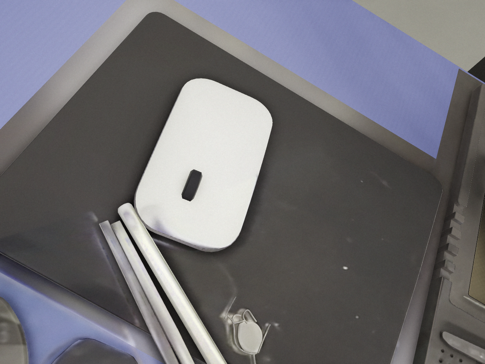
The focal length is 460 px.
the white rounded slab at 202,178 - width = 2.3 inches
